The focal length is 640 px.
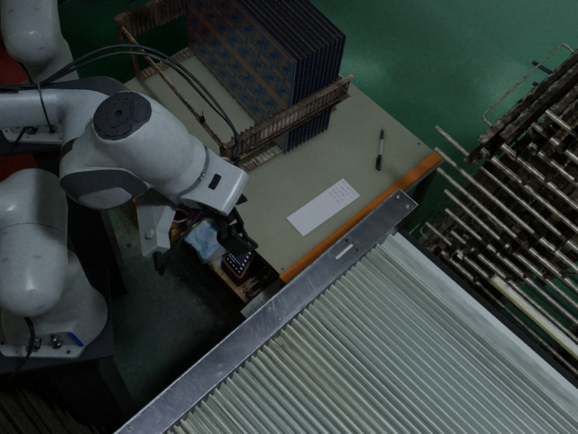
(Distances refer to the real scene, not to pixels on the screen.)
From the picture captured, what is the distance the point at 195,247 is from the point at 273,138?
0.425 metres

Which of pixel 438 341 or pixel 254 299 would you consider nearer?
pixel 438 341

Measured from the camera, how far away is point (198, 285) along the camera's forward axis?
246.0 cm

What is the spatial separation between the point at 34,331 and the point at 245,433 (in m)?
0.430

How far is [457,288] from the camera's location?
1414 millimetres

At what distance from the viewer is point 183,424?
116.8 centimetres

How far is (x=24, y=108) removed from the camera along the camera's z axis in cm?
82.0

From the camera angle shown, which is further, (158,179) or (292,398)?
(292,398)

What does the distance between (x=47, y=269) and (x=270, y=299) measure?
1.556 ft

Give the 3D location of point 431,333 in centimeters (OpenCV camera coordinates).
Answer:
(29.2, 23.9, 131.4)

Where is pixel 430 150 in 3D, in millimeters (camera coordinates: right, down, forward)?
(412, -194, 1869)

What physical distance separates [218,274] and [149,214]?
1.012 metres

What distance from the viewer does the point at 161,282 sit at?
2.453m

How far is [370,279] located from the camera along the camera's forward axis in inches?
53.92

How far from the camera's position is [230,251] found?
937mm

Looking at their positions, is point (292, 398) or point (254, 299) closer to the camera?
point (292, 398)

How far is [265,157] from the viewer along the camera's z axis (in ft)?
5.888
